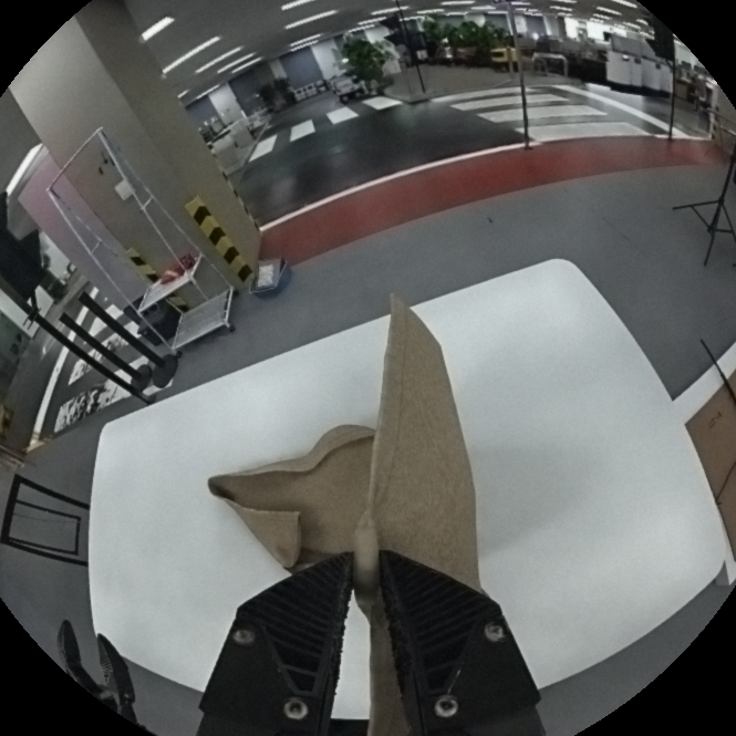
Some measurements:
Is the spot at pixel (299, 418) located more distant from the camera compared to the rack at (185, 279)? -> No.
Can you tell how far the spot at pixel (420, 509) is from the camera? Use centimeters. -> Approx. 14.5cm.
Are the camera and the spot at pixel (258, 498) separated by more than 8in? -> Yes.
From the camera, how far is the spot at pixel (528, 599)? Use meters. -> Approx. 0.243m.
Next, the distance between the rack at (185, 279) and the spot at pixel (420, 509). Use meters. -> Approx. 1.969m.
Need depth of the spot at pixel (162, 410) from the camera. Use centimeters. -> Approx. 56.2cm.
